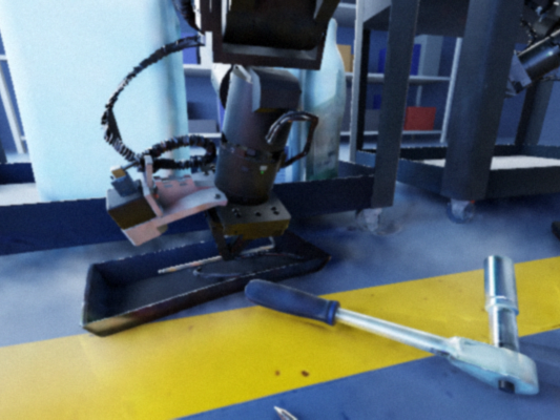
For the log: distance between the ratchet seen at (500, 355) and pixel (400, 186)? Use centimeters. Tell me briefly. Just about 70.3 centimetres.
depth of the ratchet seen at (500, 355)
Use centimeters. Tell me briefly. Somewhere near 18.1 centimetres.
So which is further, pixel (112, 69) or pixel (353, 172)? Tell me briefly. I think pixel (353, 172).
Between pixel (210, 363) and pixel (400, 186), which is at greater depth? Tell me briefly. Pixel (400, 186), by depth.
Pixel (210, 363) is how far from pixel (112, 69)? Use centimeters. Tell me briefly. It's about 30.0 centimetres.
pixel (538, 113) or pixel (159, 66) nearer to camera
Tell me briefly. That would be pixel (159, 66).
